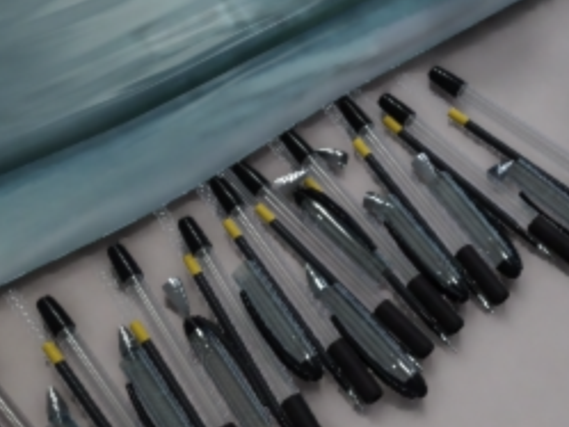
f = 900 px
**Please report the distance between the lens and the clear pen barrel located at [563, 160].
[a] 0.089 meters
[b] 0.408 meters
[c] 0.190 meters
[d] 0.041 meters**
b

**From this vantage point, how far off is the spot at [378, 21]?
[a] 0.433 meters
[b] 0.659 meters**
a

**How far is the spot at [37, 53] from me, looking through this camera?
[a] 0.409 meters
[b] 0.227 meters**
a

